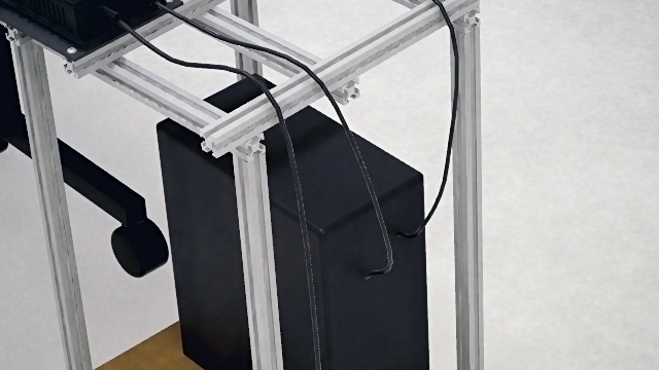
Relative to the camera, the point at x=423, y=327 sits at a depth of 7 ft.
The real-world distance between the point at x=157, y=355 and the point at x=423, y=327 is approximately 1 ft.
Looking through the camera, the point at x=349, y=354 is about 7 ft away.
Along the camera's viewing axis, the point at x=313, y=238 is 7 ft out.
The point at x=343, y=180 appears at a camera distance of 7 ft.
